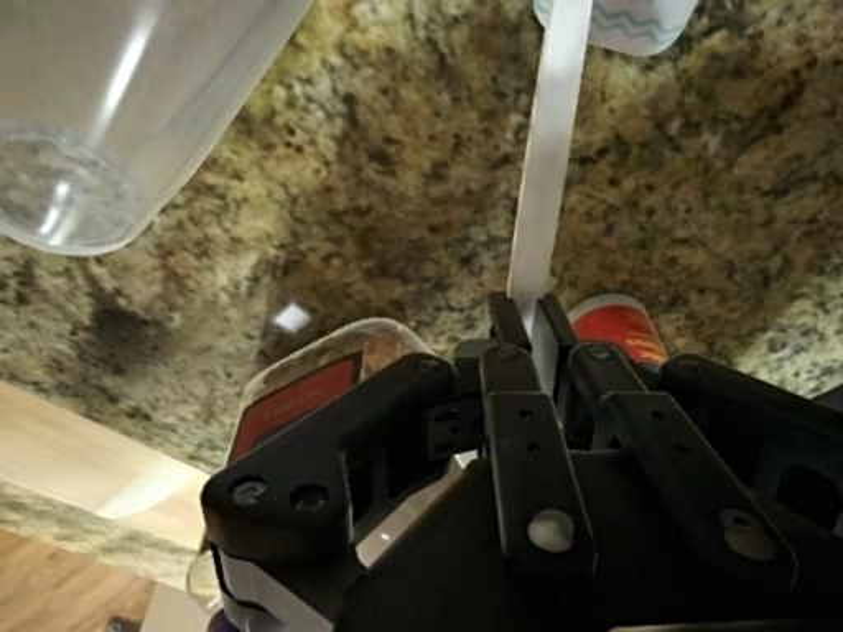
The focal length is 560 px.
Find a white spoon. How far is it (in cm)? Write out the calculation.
Position in the image: (535, 221)
Opposite edges: (523, 163), (566, 170)
Size in pixels = √((566 - 523)² + (170 - 163)²) = 44 px
True size ≈ 1.1 cm
Depth = focal length × true size / size in pixels = 560 × 1.1 / 44 = 14.0 cm
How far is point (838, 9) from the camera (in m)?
0.224
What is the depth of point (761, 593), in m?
0.069
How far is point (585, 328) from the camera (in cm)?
30.7
